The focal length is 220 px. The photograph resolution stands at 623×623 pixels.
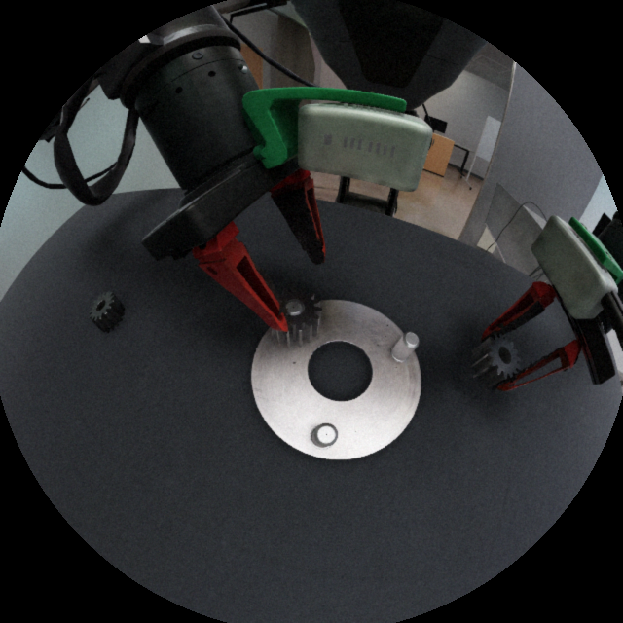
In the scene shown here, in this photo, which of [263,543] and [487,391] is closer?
[263,543]

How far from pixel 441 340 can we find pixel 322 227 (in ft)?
0.683

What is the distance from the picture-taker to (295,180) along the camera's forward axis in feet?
0.401

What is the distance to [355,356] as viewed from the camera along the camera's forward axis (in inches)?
7.14

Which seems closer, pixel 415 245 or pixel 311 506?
pixel 311 506

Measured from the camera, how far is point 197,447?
0.130 meters

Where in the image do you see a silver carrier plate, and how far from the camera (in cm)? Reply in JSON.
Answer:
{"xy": [333, 440], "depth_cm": 11.3}

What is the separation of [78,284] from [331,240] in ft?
1.372

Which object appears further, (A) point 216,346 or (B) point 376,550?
(A) point 216,346

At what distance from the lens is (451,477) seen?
11.7cm

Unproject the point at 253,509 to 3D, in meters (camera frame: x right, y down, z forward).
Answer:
(-0.040, 0.137, 0.107)

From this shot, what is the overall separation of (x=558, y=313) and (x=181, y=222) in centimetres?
52.4

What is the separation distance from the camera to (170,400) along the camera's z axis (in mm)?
148

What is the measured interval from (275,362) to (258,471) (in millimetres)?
85

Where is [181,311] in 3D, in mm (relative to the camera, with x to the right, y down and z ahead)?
(-133, -1, 201)

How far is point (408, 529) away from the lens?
0.095 metres

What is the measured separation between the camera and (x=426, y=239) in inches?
11.56

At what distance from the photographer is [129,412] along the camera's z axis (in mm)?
135
